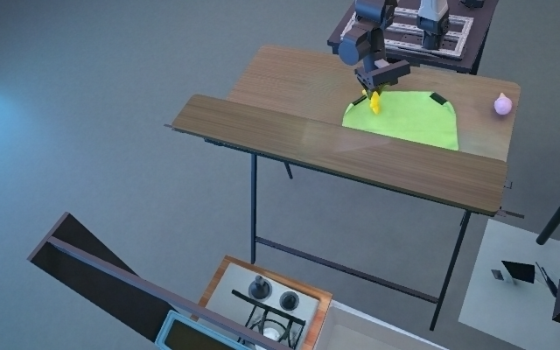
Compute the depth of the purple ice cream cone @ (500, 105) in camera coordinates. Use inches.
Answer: 42.0 in.
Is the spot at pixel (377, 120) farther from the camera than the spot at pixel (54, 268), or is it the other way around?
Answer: The spot at pixel (377, 120).
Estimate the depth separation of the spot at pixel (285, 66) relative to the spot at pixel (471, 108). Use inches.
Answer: 8.6 in.
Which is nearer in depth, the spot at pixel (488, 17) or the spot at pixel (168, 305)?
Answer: The spot at pixel (168, 305).
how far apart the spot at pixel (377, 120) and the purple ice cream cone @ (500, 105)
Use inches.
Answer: 12.0 in.
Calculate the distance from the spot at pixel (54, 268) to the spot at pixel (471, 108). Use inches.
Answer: 40.5 in.
